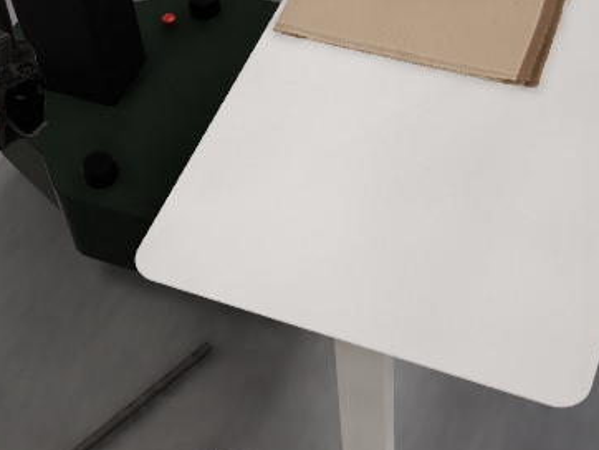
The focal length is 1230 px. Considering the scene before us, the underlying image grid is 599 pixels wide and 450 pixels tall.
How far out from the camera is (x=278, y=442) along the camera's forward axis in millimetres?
2301

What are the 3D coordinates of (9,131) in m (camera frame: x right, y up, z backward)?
(-0.408, 0.131, -1.711)

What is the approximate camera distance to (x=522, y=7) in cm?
182.1

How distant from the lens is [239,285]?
1565 mm

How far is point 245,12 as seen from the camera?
2538 mm

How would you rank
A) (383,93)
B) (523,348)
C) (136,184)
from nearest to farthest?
(523,348) → (383,93) → (136,184)

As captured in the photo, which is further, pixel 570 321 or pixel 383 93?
pixel 383 93

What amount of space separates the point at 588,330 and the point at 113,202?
1.041 m

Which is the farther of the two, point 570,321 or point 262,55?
point 262,55

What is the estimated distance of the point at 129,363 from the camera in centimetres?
241.9

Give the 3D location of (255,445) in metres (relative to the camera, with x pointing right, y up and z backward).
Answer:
(-0.082, -0.411, -2.299)

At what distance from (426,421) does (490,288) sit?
82.7 cm

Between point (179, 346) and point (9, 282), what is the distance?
404mm

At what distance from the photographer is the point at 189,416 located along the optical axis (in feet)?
7.685

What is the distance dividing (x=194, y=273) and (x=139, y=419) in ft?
2.756

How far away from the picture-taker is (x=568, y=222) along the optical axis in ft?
5.223

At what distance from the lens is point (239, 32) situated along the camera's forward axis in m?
2.504
